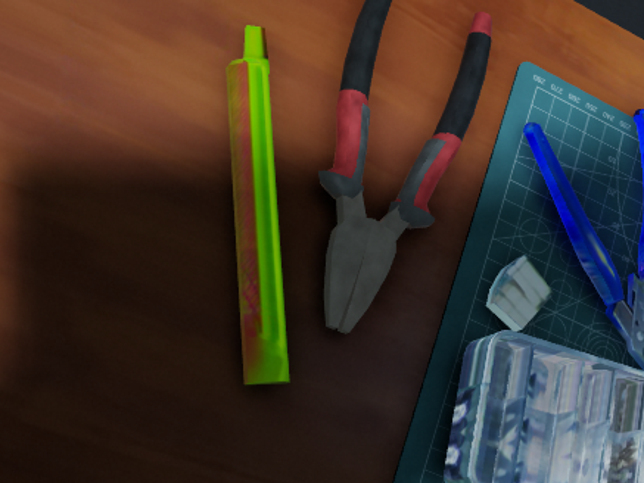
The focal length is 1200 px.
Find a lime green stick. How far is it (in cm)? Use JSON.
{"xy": [255, 87], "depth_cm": 49.9}
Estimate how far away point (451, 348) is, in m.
0.520
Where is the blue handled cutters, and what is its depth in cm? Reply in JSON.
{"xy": [643, 340], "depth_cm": 55.3}
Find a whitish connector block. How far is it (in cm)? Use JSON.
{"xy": [512, 281], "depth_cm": 52.9}
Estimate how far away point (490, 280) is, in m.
0.533
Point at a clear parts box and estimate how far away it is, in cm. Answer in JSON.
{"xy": [574, 413], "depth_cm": 51.5}
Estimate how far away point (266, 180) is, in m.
0.493
